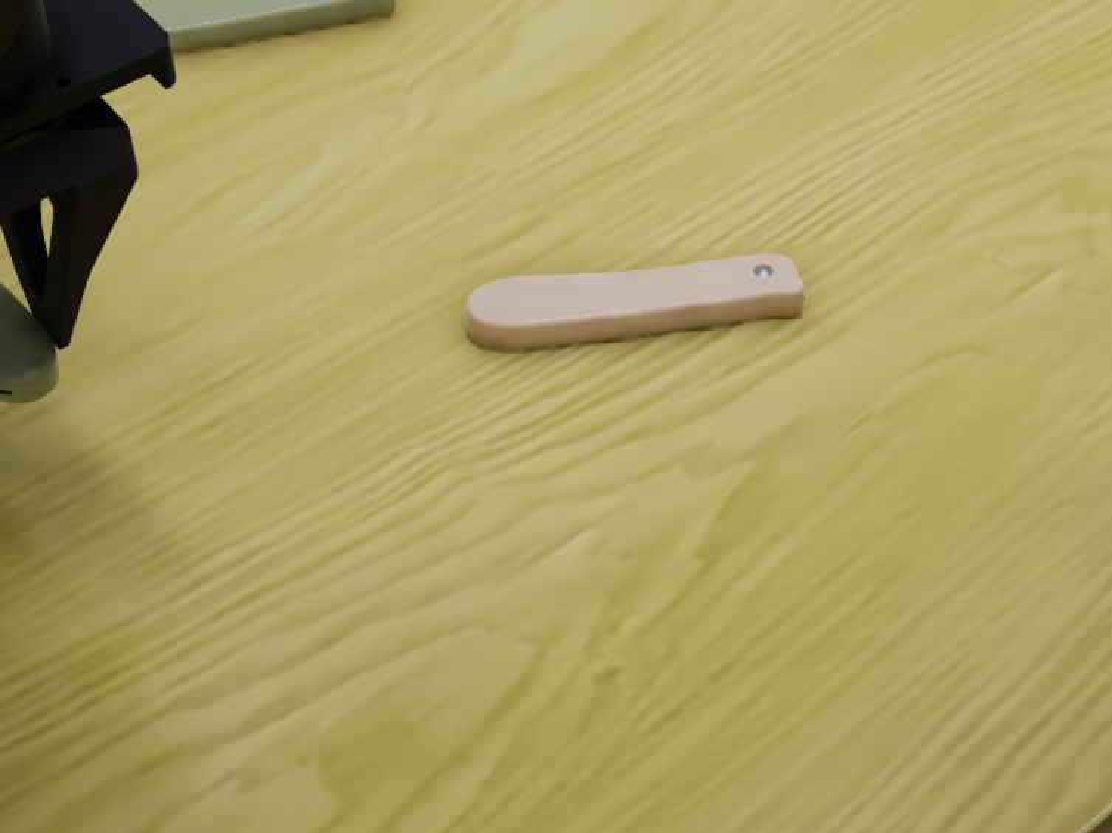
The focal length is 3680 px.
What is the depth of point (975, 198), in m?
1.149
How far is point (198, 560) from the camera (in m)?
1.022
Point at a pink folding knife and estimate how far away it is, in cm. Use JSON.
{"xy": [492, 312], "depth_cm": 108.7}
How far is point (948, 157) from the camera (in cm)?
116.5
